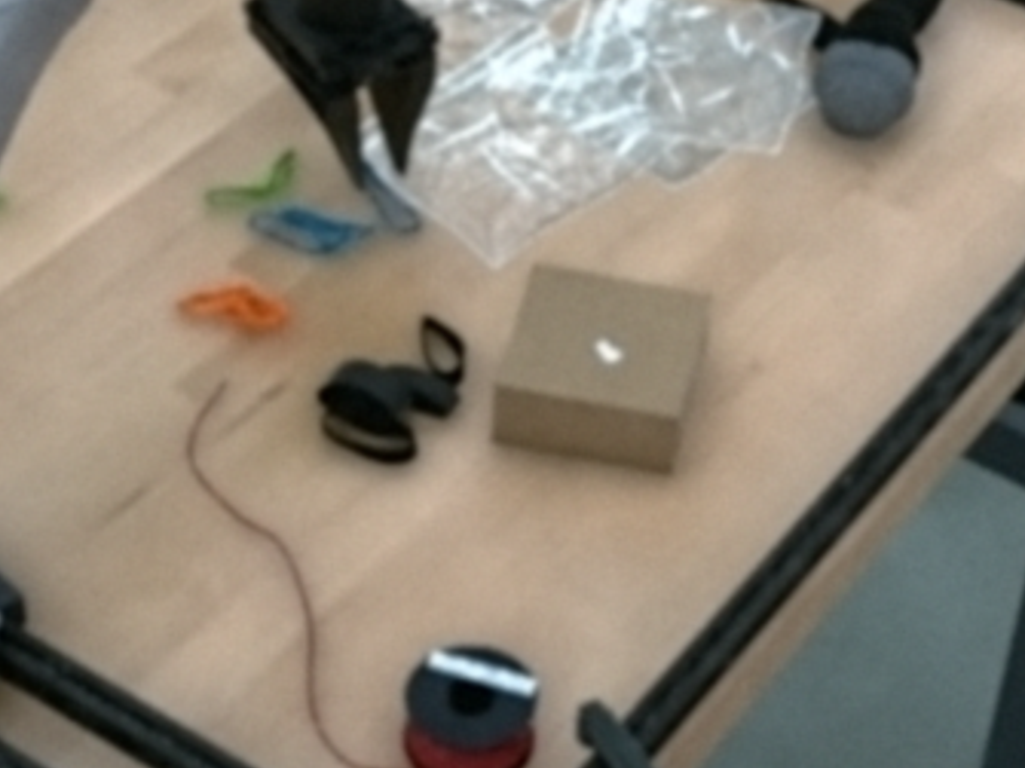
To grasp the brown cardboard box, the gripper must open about 0.11 m.
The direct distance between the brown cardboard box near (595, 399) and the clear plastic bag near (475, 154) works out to 0.25 m.
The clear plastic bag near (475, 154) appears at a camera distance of 1.65 m.
